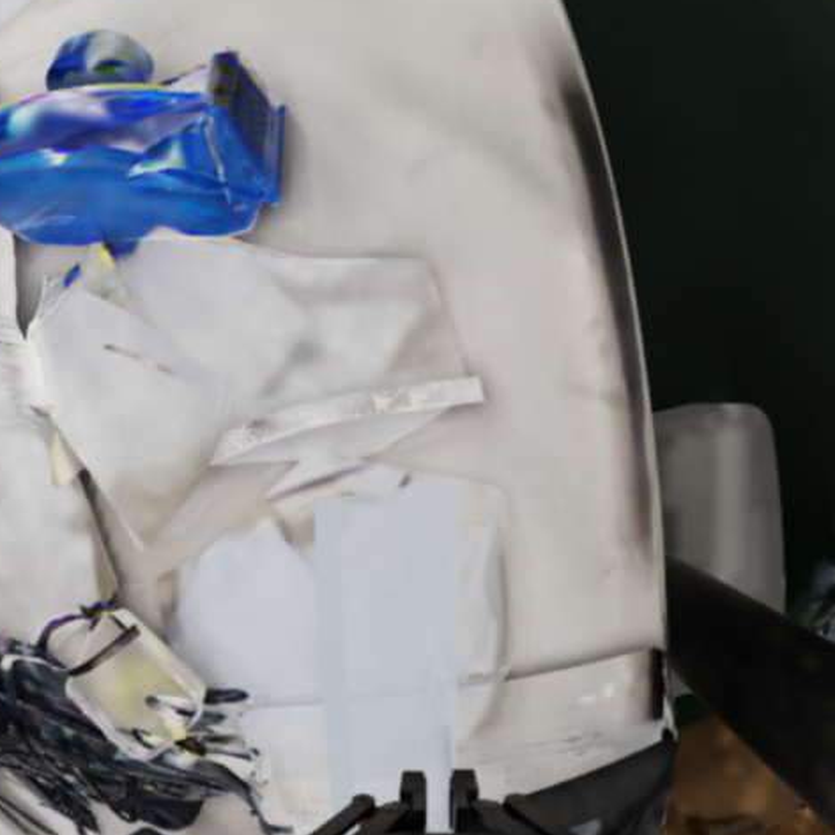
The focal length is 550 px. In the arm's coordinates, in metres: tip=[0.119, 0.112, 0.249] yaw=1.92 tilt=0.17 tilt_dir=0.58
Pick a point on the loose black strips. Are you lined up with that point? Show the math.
Loose black strips: pixel (232, 782)
Going straight down, the gripper lands at: (422, 627)
Offset right in the picture ~ -0.130 m
Offset up in the picture ~ -0.113 m
Picture right, in the arm's axes = (cos(yaw), sin(yaw)) = (cos(1.92), sin(1.92)) = (-0.342, 0.940)
Picture up, in the arm's axes = (-sin(yaw), cos(yaw)) = (-0.940, -0.342)
Move = offset right * picture right + offset up * picture up = -0.130 * (-0.342, 0.940) + (-0.113) * (-0.940, -0.342) = (0.151, -0.084) m
Goal = tip + move = (0.119, 0.112) + (0.151, -0.084) = (0.270, 0.028) m
Length of the move = sqrt(0.151**2 + (-0.084)**2) = 0.173 m
Lined up (within 0.02 m)? 0.173 >= 0.02, so no
